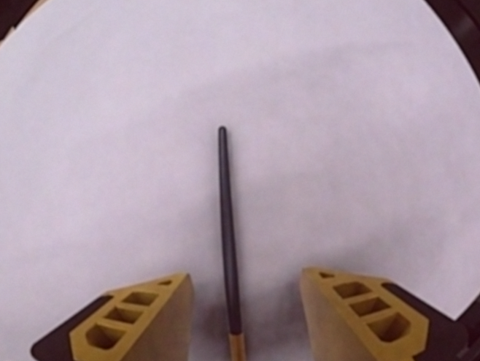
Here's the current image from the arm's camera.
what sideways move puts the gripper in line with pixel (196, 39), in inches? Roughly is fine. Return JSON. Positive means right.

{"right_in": -1}

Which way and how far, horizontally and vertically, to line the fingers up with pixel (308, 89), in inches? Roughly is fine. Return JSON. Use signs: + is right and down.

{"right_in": 1, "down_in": -3}

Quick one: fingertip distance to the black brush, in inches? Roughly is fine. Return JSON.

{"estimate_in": 1}

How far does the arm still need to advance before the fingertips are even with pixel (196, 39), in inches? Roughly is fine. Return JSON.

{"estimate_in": 3}

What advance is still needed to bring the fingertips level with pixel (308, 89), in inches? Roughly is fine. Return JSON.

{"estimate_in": 2}

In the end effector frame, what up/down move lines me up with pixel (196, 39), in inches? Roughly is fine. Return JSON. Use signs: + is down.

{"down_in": -4}

